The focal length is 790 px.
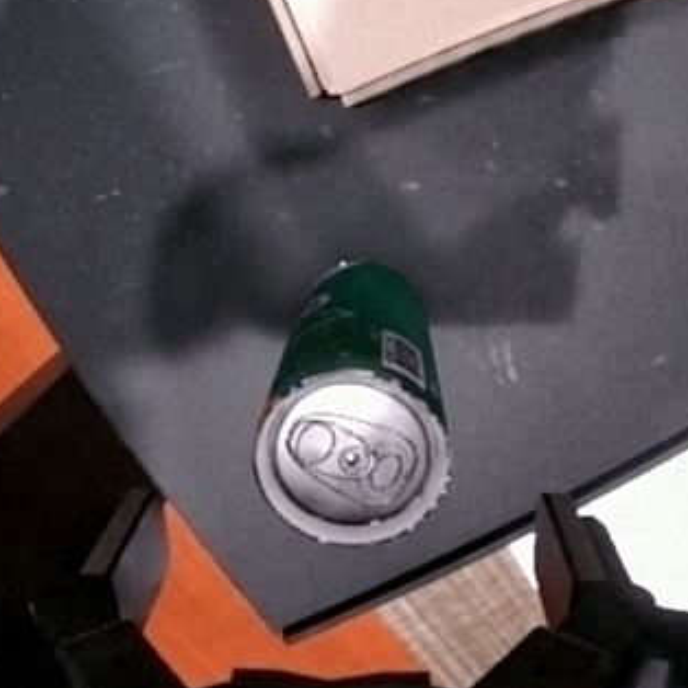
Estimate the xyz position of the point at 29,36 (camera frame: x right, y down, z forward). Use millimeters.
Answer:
(-133, -128, 295)

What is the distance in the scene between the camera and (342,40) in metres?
0.198

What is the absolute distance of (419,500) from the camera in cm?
21.1

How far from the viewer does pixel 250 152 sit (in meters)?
0.308

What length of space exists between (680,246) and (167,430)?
23.9 centimetres

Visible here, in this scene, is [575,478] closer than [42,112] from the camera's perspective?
No

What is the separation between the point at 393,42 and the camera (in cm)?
19.8

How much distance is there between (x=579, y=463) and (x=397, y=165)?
15.7 cm

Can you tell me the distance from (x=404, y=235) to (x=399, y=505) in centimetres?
13.7

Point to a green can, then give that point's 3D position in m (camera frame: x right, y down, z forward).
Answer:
(358, 342), at (0.004, 0.000, 0.214)

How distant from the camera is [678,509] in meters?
0.354

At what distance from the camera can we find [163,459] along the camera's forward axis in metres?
0.353

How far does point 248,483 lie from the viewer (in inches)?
13.97

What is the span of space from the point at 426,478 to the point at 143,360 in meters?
0.173

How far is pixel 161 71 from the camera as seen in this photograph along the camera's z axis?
299 millimetres

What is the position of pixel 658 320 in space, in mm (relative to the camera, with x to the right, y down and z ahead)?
(136, -10, 322)
